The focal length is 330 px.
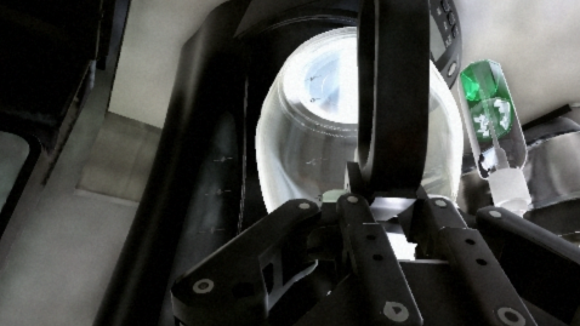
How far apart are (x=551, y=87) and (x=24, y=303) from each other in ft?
1.888

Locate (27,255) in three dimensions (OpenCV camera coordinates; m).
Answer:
(-0.265, 0.094, 0.367)

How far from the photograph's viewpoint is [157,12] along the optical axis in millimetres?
297

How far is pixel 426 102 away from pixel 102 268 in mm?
400

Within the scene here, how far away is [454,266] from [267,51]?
0.717 ft

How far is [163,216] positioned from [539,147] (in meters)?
0.354

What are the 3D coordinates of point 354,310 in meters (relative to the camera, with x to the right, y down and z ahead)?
(0.016, 0.036, 0.080)

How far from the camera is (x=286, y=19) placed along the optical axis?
0.774ft

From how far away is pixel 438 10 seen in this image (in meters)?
0.240

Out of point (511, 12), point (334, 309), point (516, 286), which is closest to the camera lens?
point (334, 309)

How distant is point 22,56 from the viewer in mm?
303

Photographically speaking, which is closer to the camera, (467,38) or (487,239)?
(487,239)

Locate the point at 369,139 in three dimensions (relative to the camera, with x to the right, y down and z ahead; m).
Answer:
(0.041, -0.012, 0.168)

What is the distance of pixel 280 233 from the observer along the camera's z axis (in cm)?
10.5

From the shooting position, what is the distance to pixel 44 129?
0.300 meters

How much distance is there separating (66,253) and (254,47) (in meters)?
0.307

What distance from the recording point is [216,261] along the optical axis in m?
0.093

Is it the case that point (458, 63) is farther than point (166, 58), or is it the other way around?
point (166, 58)

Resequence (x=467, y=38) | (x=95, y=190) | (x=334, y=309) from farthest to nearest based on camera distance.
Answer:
(x=95, y=190) → (x=467, y=38) → (x=334, y=309)

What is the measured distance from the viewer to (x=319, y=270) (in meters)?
0.180

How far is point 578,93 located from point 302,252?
385 millimetres

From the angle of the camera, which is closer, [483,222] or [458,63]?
[483,222]

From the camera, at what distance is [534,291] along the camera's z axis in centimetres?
10.2
